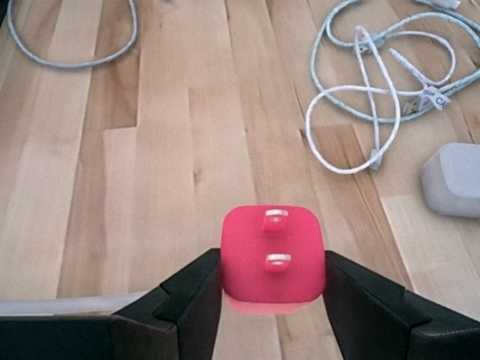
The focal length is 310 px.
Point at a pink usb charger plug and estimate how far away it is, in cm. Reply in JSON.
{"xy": [275, 250], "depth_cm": 9.9}
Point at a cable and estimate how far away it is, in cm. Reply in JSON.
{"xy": [99, 62], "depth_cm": 29.7}
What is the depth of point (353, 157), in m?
0.251
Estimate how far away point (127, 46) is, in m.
0.309
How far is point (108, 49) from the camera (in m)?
0.315
